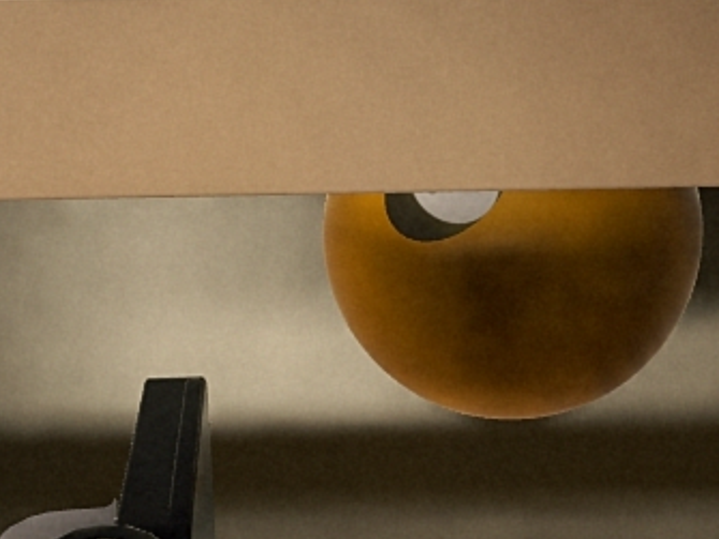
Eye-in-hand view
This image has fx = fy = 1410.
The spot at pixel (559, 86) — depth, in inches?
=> Approx. 4.8in.
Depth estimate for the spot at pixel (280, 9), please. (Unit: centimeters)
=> Approx. 11.7cm.
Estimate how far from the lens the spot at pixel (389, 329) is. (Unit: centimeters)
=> Approx. 21.6cm.
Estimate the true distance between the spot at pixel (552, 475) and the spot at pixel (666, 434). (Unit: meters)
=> Approx. 0.024m.
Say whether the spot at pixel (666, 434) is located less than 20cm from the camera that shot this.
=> No.
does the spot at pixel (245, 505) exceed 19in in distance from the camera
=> No.
